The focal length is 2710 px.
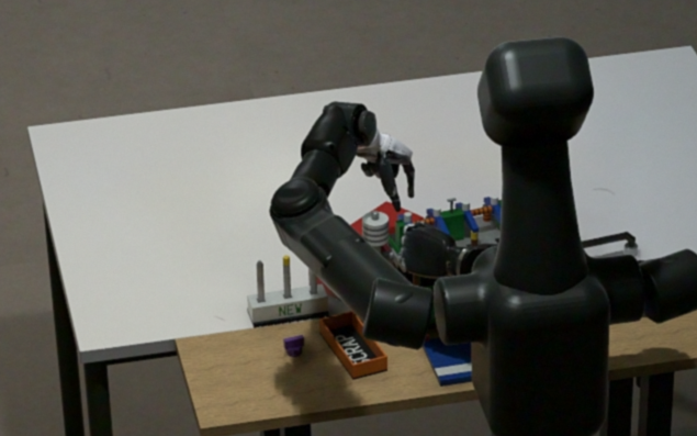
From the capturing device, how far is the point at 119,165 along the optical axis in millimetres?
5060

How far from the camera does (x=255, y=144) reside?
5116mm

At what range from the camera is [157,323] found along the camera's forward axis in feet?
15.17

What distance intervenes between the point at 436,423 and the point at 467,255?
136.2cm

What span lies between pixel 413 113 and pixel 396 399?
0.92 meters

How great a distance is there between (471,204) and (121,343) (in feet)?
2.42

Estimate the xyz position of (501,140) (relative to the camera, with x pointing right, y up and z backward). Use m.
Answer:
(0.219, 0.112, -3.886)

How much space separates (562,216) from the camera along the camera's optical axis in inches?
153.00

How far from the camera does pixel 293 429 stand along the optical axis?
4.42m

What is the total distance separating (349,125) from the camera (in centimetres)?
435.4

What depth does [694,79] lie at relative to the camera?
17.379ft

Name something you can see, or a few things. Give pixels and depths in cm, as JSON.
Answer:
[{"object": "rack", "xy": [272, 311], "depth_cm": 460.4}, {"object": "scrap tray", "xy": [364, 356], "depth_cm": 452.4}, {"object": "bent black rod", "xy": [606, 239], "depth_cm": 473.9}]

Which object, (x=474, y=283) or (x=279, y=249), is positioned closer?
(x=474, y=283)

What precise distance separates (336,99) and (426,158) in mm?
281

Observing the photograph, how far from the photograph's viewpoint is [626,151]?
507.5 centimetres

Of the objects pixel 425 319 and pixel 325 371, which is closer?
pixel 425 319

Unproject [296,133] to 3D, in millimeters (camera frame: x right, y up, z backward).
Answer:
(-98, 161, -5148)

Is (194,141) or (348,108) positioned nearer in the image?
(348,108)
